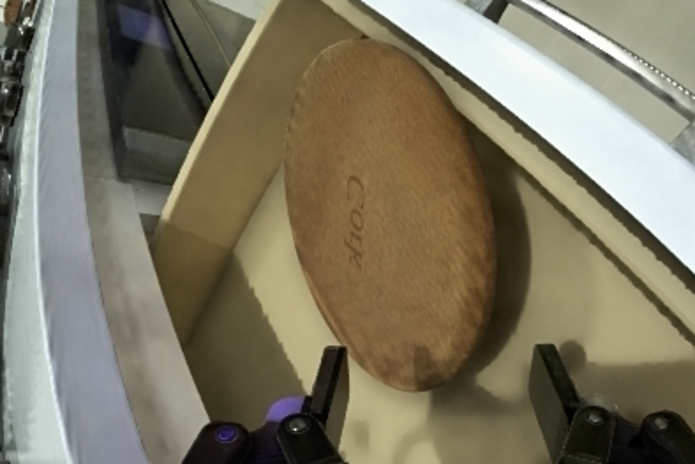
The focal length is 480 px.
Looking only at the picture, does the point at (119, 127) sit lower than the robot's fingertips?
No.
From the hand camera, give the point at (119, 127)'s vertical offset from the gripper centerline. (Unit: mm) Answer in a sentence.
The TCP, moving up or down in the tool frame to center on the point at (119, 127), needs to go 54 mm up.
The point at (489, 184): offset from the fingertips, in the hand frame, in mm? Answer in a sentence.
The end effector reaches the point at (489, 184) with its fingertips after moving 32 mm to the right, 37 mm up and 101 mm forward.
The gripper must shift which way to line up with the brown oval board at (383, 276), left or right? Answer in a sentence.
To line up with the brown oval board at (383, 276), the gripper must shift left.
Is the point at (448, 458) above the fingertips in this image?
No.
